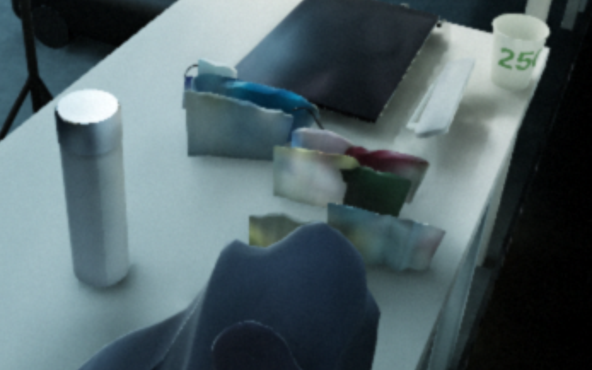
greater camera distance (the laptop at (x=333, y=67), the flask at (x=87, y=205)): The laptop
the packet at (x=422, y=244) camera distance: 1.04 m
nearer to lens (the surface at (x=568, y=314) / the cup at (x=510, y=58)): The cup at (x=510, y=58)
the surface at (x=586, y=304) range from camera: 2.07 m
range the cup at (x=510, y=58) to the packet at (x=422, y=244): 0.42 m
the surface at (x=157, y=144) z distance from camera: 1.21 m
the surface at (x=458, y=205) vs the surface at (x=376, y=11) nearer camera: The surface at (x=458, y=205)
